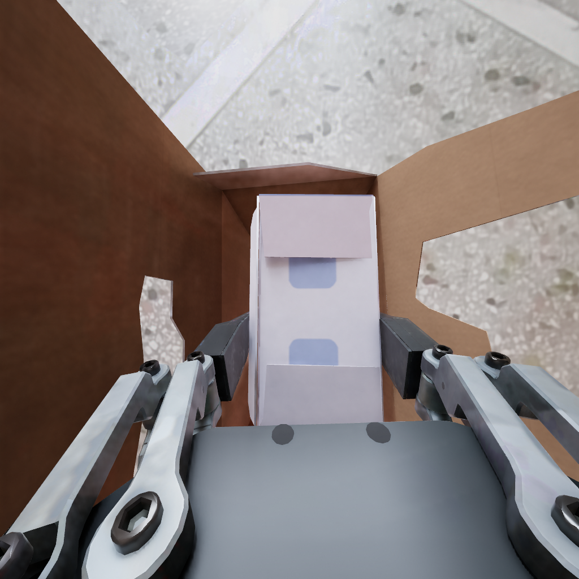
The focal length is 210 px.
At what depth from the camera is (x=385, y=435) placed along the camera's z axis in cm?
4.2

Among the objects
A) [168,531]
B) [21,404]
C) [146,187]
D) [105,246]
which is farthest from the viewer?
[146,187]

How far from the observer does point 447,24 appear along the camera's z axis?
39.4 cm

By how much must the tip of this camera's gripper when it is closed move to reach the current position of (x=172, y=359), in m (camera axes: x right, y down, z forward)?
(-0.207, 0.103, 0.218)

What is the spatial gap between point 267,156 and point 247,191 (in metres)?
0.215

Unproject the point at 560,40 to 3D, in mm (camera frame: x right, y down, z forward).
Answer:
(485, -447, 381)

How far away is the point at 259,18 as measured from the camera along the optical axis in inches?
16.23

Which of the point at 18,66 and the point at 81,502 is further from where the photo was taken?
the point at 18,66

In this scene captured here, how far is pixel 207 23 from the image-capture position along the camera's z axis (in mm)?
416

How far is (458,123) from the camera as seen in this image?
37.4 cm

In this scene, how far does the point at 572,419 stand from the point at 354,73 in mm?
555

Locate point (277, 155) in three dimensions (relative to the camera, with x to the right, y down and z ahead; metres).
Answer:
(-0.021, -0.242, 0.382)

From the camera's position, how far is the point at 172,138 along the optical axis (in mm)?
144

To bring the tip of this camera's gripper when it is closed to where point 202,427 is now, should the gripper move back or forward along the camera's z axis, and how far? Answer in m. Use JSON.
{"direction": "back", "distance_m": 0.071}

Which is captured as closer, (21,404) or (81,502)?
(81,502)

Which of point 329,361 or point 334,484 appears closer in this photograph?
point 334,484

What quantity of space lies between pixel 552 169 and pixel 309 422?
0.188 m

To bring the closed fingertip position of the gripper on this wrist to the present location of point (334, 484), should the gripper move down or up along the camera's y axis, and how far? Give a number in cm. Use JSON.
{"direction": "down", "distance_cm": 1.8}

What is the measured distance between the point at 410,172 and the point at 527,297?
338 mm

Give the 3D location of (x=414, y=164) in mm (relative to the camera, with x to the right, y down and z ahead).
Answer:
(106, -106, 180)

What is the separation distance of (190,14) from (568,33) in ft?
2.305

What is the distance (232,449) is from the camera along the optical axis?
42mm

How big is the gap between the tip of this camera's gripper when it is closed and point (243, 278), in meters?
0.177

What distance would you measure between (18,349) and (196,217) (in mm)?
126

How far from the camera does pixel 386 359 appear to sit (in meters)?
0.092

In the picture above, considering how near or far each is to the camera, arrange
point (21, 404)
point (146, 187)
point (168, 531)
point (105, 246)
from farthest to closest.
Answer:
point (146, 187)
point (105, 246)
point (21, 404)
point (168, 531)

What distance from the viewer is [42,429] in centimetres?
7.2
